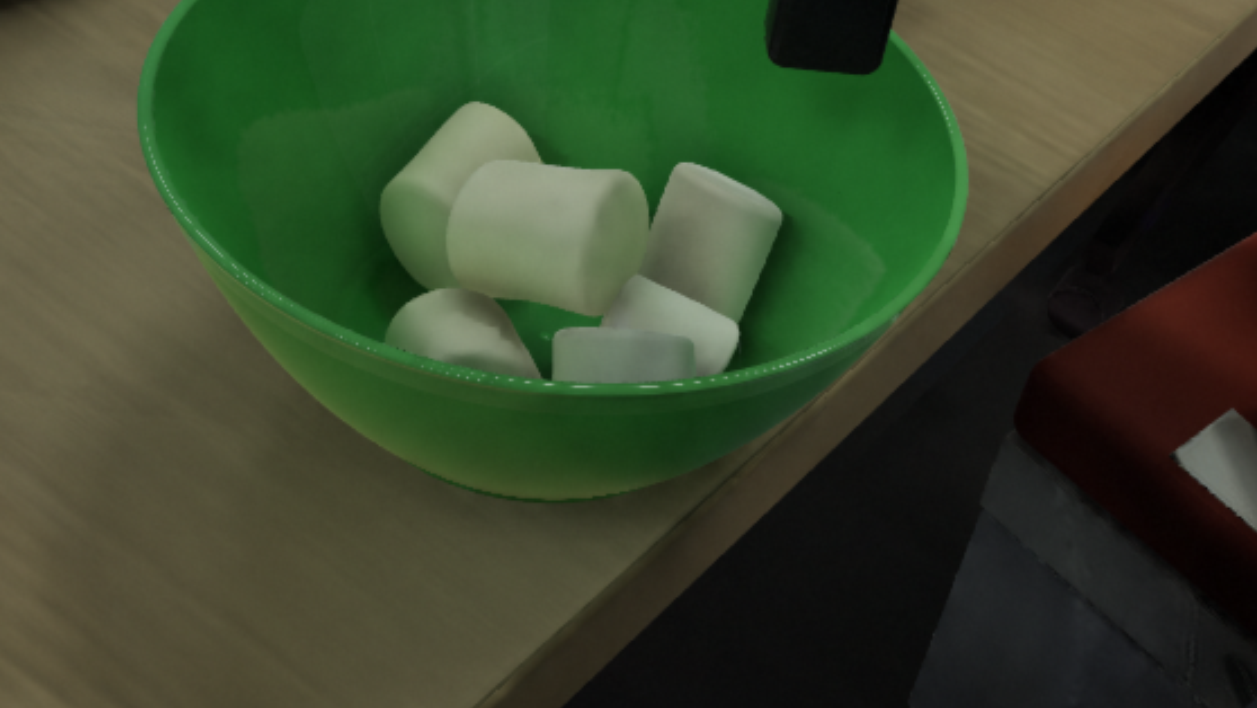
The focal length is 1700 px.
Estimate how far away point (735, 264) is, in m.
0.37
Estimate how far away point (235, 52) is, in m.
0.34
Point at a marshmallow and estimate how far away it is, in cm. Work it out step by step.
Location: (555, 231)
Endpoints: (446, 228), (646, 246)
Size in the image = √((646 − 446)² + (246 − 228)²) = 201 px
Physical size ≈ 4.2 cm
Distance = focal length × physical size ÷ size in the image = 1700 × 4.2 ÷ 201 = 35.5 cm
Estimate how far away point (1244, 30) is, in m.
0.55
